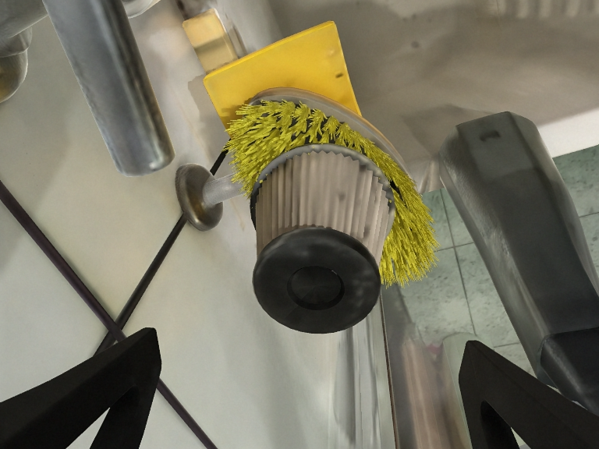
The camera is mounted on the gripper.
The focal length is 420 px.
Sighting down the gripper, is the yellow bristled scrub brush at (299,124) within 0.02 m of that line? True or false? false
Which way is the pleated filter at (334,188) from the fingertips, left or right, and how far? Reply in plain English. 0.008 m to the right to line up with the pleated filter.
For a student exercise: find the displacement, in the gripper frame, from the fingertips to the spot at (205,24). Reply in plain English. 0.085 m to the left, 0.077 m up and 0.263 m forward in the hand's frame.
